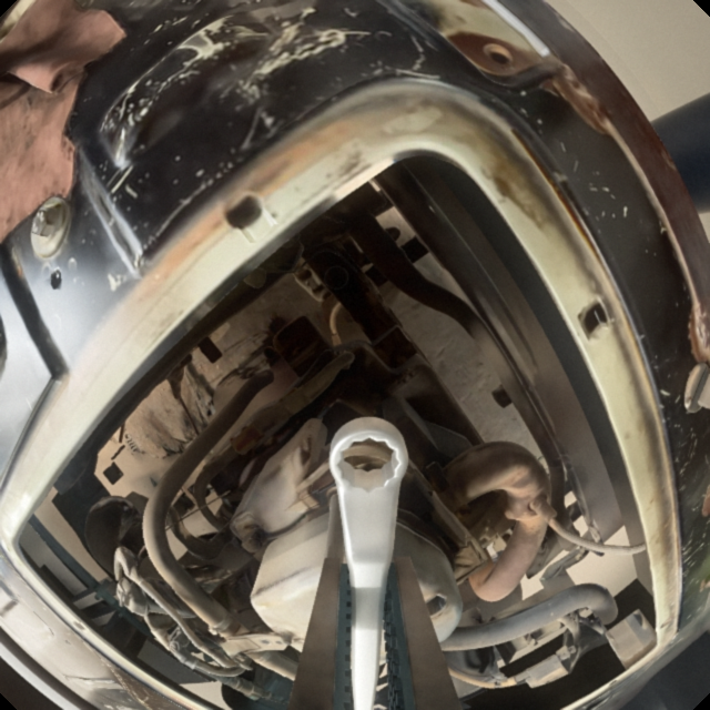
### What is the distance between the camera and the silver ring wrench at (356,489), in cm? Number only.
7.8

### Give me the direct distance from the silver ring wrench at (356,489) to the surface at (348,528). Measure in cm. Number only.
1.0

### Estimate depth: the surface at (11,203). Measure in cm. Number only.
10.4

